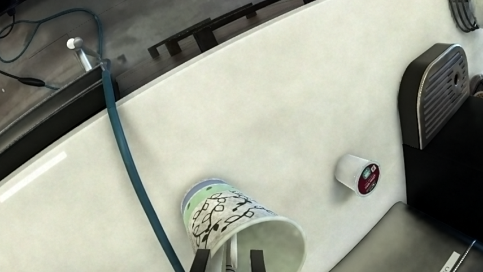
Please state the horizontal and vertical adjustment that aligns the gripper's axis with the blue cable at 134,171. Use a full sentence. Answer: For the TCP to aim directly at the blue cable at 134,171, the required in-plane correction is 0.078 metres to the left and 0.035 metres up.
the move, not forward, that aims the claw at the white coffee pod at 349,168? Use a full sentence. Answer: Aligning the claw with the white coffee pod at 349,168 in the gripper frame takes 0.141 metres to the right and 0.012 metres up.
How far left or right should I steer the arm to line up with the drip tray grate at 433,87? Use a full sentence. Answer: Taken left-right from the claw, the drip tray grate at 433,87 is located 0.294 metres to the right.
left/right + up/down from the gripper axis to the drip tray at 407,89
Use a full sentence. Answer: In the tool frame, pointing the fingers straight at the drip tray at 407,89 calls for a shift of 0.249 metres to the right and 0.115 metres up.
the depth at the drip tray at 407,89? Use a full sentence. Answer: The depth of the drip tray at 407,89 is 0.373 metres.
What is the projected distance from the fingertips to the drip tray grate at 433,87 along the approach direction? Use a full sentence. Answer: In the pointing direction, the distance still to close between the jaws and the drip tray grate at 433,87 is 0.229 metres.
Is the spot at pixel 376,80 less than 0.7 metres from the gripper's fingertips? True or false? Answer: True
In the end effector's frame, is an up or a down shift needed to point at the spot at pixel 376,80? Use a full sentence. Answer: To aim directly at the spot at pixel 376,80, the end effector must shift, in its own frame, up.
